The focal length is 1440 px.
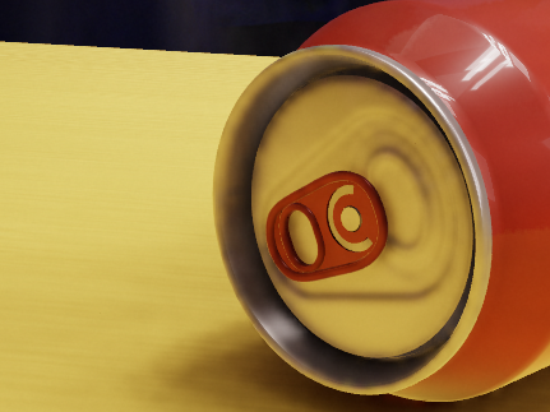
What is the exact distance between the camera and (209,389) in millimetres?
238

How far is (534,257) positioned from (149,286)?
0.345 feet

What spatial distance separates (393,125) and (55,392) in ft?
0.233

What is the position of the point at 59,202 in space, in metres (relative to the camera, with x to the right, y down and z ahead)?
(-0.053, -0.001, 0.357)

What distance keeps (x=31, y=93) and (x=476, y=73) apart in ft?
1.037

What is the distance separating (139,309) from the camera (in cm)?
27.7

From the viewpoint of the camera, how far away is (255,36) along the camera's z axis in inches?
44.01

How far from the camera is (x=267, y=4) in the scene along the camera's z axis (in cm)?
111.4

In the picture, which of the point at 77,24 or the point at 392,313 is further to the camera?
the point at 77,24

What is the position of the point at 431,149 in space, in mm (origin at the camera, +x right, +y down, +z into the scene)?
(23, -8, 211)

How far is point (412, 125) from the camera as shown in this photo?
0.696ft

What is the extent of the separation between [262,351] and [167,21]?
75.4cm

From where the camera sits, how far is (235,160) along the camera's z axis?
236mm

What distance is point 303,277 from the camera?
231 millimetres

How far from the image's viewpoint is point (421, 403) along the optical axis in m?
0.234

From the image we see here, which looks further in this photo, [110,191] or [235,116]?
[110,191]

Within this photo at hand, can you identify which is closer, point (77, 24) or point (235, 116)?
point (235, 116)
